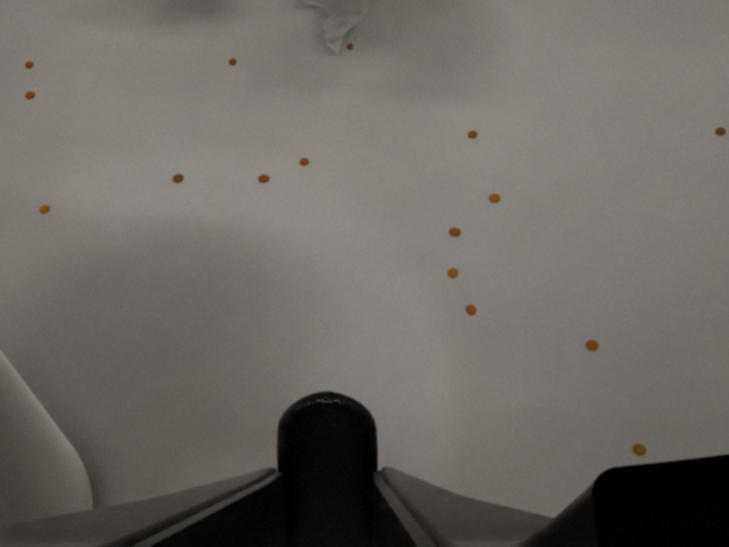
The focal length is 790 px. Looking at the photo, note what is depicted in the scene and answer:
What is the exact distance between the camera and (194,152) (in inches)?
12.46

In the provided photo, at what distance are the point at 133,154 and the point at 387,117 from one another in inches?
4.08

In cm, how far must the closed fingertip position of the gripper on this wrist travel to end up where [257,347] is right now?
16.6

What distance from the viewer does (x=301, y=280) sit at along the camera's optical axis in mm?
281

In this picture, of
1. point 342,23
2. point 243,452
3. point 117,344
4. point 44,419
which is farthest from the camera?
point 342,23

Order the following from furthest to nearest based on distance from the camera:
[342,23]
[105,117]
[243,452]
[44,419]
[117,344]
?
[342,23] → [105,117] → [117,344] → [243,452] → [44,419]

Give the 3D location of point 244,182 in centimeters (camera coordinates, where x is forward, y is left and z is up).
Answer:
(30.7, 4.7, 3.5)

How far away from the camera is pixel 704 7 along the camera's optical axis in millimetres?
365

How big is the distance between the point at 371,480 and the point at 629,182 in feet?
0.78

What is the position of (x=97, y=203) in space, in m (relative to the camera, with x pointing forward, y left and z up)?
(0.302, 0.102, 0.027)

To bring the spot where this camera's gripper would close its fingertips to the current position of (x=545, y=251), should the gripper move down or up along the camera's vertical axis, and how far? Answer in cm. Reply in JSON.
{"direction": "up", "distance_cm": 3.7}

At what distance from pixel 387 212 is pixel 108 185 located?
0.11 meters

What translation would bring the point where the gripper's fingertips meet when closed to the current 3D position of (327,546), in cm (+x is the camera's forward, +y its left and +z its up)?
(0.0, 0.0, -0.6)

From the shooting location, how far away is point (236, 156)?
31.5 cm

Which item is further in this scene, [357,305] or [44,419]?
[357,305]

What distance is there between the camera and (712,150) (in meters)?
0.31

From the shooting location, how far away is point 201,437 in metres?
0.25

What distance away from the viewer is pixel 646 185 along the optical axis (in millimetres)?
304

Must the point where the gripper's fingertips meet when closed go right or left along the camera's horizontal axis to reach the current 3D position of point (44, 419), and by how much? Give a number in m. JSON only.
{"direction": "left", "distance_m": 0.078}

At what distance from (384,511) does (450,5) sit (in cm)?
33.5

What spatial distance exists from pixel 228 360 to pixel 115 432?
0.04m

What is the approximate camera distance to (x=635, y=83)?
1.104ft

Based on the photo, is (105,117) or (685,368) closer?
(685,368)

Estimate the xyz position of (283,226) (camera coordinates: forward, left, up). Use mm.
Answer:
(295, 30, 18)

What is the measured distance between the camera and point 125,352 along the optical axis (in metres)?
0.27

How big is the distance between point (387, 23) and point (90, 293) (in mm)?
181

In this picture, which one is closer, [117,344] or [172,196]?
[117,344]
